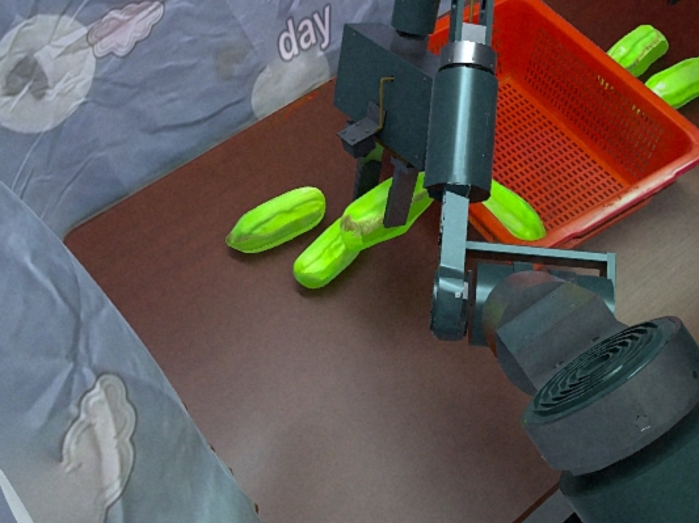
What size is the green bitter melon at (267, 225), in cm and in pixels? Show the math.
Physical size ≈ 11.9 cm
Opposite edges: (228, 244), (325, 198)
Size in pixels = sqrt((325 - 228)^2 + (244 - 198)^2) = 107 px
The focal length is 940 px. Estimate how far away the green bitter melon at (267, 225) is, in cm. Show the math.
Depth = focal length * physical size / size in pixels = 940 * 11.9 / 107 = 104.5 cm
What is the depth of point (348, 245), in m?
0.916
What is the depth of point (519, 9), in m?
1.161
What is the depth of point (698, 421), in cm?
34.3
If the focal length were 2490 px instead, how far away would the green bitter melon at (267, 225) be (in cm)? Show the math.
Depth = focal length * physical size / size in pixels = 2490 * 11.9 / 107 = 276.9 cm
